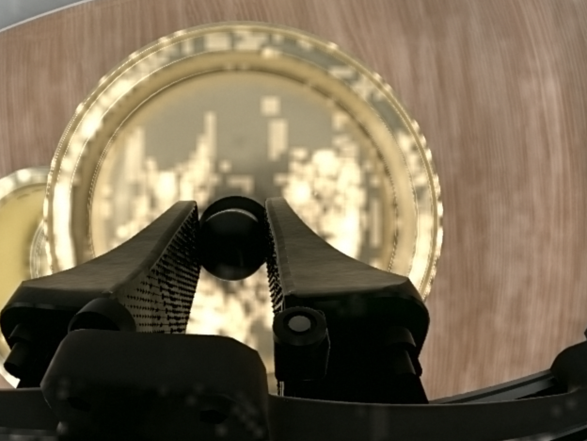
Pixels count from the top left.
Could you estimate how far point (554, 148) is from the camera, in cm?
It's about 26.4 cm away.
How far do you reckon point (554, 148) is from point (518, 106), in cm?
It's about 5.1 cm.
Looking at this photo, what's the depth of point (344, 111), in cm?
14.6 cm, roughly.
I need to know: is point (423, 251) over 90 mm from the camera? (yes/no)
Yes
